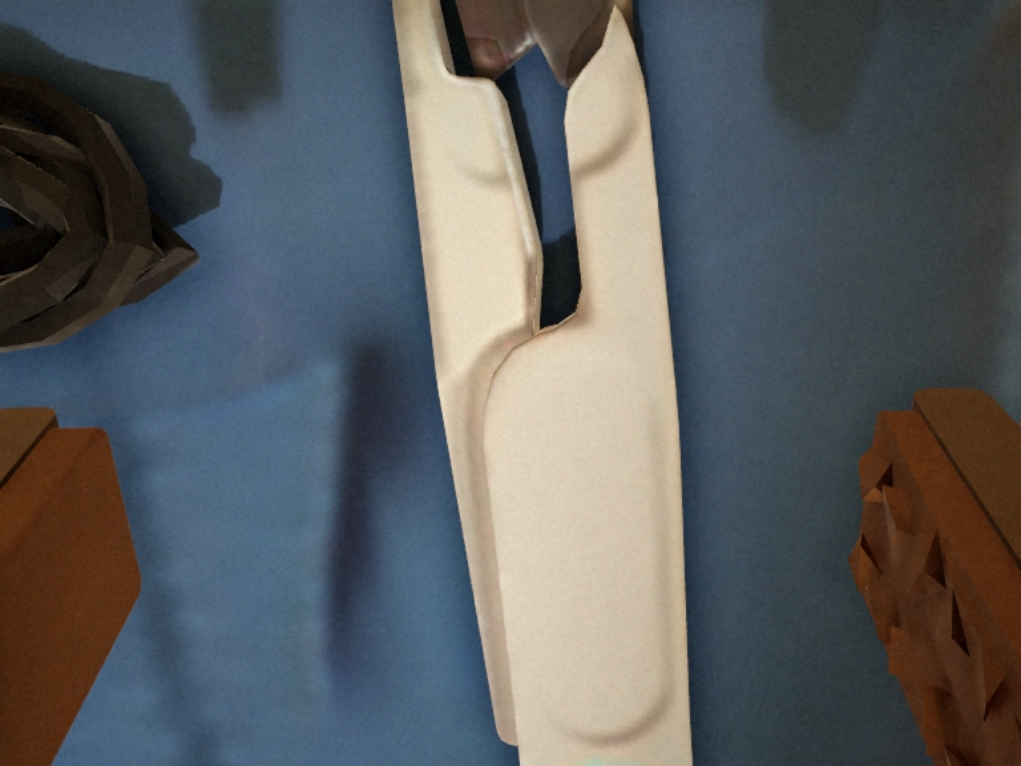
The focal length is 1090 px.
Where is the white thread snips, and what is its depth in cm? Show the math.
Location: (545, 601)
Edge pixels: (438, 395), (673, 367)
Span in the image = √((673 − 438)² + (395 − 367)²) = 237 px
Real span ≈ 2.1 cm
Depth = focal length × real span / span in the image = 1090 × 2.1 / 237 = 9.7 cm
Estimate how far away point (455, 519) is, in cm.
10.9
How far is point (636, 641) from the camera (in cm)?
9.9
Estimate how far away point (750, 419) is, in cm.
10.5
